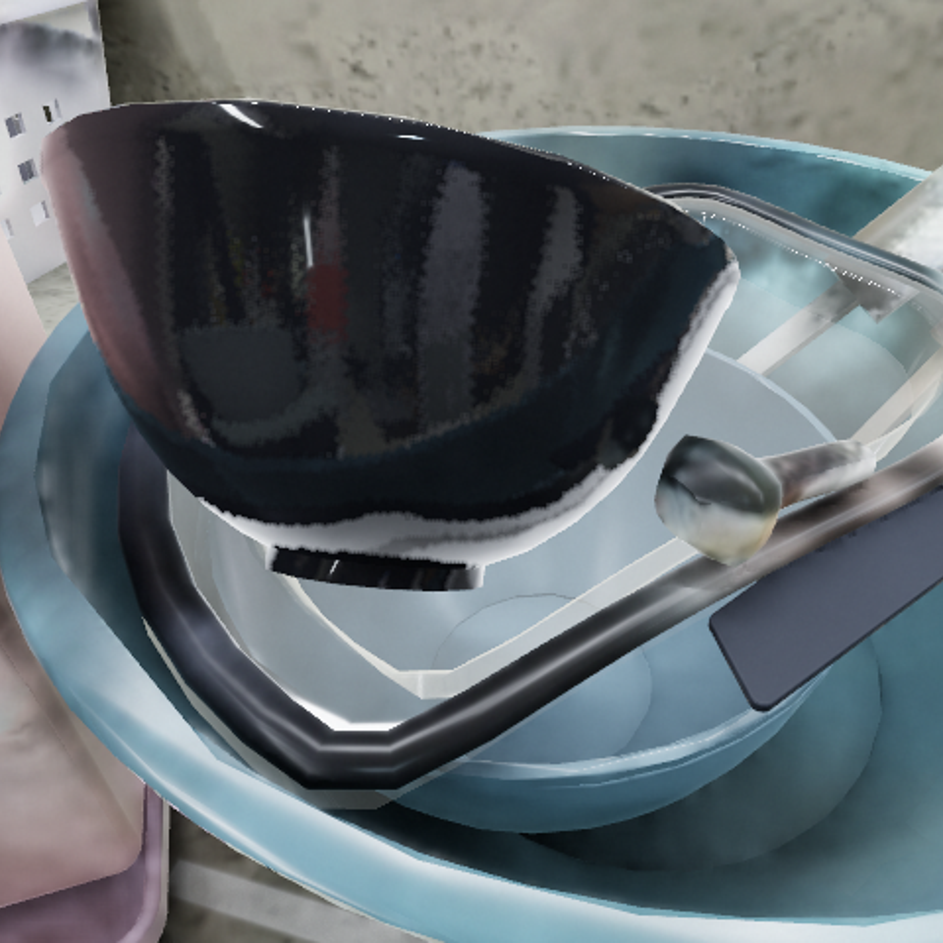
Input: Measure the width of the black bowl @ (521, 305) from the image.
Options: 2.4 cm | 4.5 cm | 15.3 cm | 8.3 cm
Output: 8.3 cm
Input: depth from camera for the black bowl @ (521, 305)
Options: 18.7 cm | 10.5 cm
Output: 10.5 cm
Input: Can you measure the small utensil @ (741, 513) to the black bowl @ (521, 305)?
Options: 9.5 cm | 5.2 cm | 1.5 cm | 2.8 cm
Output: 5.2 cm
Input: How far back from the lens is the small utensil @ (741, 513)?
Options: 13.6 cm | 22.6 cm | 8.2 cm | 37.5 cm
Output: 13.6 cm
